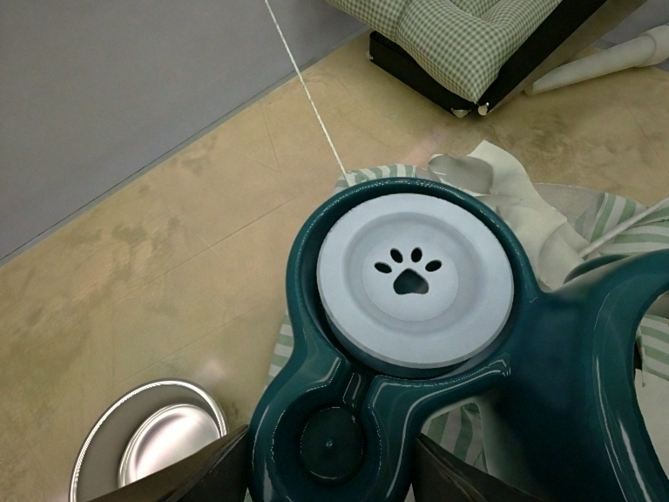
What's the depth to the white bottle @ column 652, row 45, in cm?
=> 43.9cm
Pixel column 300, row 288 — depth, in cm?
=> 14.2cm
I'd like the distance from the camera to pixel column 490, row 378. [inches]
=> 4.7in
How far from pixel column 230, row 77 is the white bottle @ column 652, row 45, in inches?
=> 23.7in
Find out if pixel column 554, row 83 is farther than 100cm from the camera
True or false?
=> false
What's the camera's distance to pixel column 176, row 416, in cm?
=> 27.9cm
